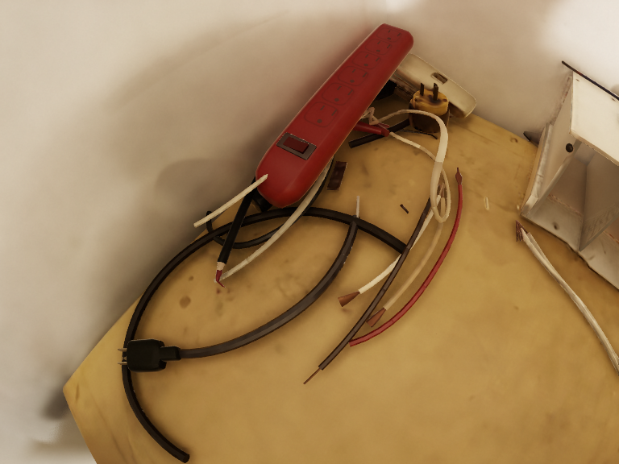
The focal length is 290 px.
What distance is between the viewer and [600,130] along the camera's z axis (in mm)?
131

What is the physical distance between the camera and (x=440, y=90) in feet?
0.97

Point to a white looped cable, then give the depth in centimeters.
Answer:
[434,181], 19.9 centimeters

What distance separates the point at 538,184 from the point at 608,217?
0.08m

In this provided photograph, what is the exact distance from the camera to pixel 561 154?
169 millimetres

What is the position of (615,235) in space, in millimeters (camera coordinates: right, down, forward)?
(329, 4, 184)

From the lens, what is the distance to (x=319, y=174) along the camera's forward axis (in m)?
0.26

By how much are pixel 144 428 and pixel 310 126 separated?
30.3 cm

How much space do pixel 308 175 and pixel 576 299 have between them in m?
0.27

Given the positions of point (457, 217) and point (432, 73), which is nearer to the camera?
point (457, 217)

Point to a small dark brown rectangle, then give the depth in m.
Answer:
[334,177], 0.285 m

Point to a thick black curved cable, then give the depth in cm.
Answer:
(195,244), 26.4 cm

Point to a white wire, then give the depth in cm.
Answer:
[344, 300], 21.5 cm

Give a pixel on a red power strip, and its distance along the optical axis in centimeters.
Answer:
[292,150], 24.4 centimeters

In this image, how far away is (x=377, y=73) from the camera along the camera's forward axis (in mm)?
265

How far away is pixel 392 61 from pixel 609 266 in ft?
1.05

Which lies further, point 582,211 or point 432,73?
point 432,73

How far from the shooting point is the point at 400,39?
277 mm

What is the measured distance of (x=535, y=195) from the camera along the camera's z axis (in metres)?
0.20

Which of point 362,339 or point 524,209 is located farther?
point 524,209

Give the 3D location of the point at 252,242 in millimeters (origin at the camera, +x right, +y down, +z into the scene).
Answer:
(-50, 9, 249)

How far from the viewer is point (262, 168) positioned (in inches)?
9.67
